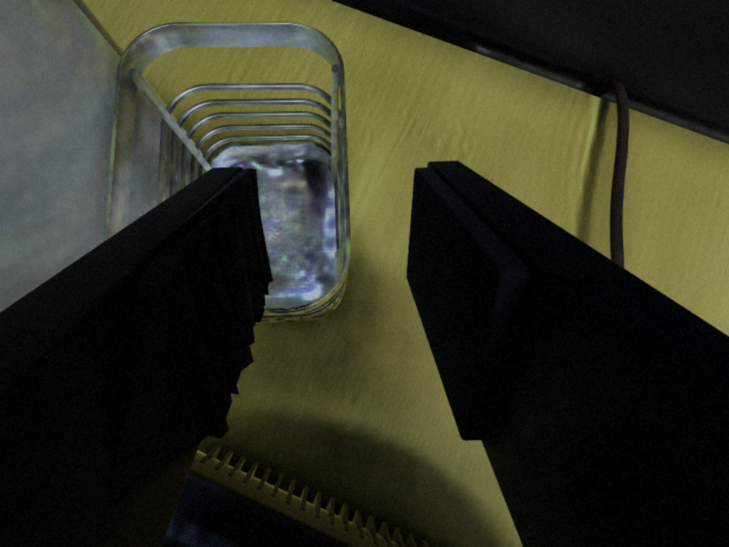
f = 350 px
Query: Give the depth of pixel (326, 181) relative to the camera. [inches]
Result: 8.3
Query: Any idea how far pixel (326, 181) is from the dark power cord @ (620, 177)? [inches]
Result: 6.6
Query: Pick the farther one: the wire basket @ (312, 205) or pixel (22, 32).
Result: wire basket @ (312, 205)
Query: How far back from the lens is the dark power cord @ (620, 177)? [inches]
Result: 8.4
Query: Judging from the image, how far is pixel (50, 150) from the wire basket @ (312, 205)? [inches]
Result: 5.0
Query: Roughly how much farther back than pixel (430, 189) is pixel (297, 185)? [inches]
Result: 5.8
